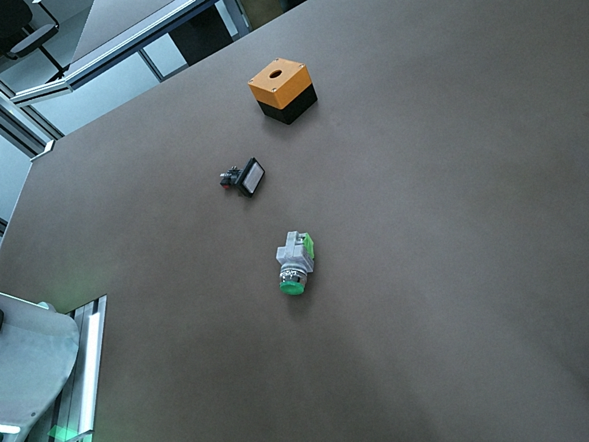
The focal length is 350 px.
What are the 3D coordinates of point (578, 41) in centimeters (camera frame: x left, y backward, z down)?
(-36.5, -45.2, -23.1)

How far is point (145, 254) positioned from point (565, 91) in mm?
584

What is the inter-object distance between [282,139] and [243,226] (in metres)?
0.168

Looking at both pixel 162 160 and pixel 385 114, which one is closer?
pixel 385 114

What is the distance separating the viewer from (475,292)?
0.318 m

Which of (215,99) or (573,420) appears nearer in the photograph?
(573,420)

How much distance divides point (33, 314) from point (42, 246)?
0.905ft

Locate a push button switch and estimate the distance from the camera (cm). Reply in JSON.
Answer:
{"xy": [293, 274], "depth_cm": 36.1}

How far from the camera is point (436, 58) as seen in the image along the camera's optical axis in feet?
1.762

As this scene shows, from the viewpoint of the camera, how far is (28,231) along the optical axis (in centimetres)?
68.3

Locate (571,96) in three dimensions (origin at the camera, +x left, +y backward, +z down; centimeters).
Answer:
(-32.0, -40.5, -14.3)

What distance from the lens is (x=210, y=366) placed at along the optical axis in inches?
14.61

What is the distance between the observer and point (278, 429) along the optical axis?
0.311m

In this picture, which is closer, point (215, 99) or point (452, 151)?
point (452, 151)

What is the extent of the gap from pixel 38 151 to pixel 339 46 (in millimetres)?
772

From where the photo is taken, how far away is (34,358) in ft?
1.239

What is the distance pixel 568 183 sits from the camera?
0.346 meters

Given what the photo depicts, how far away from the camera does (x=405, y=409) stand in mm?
285
